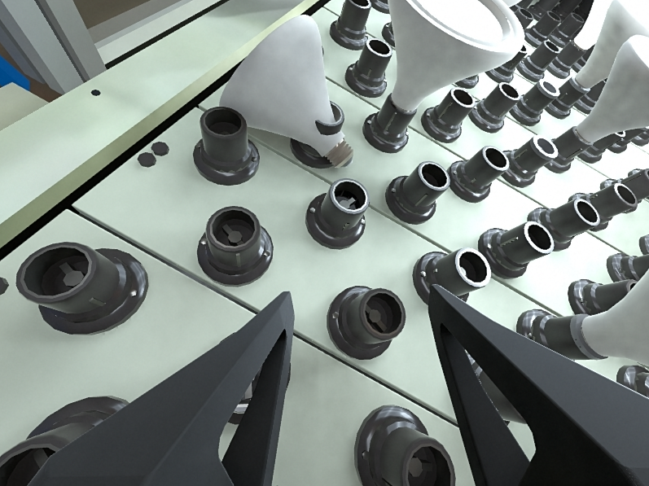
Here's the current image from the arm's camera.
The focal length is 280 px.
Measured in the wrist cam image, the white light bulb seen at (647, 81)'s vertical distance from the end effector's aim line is 7.9 centimeters up.
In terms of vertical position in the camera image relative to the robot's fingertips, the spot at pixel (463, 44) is further up.
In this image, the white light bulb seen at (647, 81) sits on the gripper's right.
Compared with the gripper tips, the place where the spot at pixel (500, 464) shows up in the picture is lower.
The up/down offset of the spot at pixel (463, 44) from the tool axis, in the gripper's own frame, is 10.2 centimeters up.
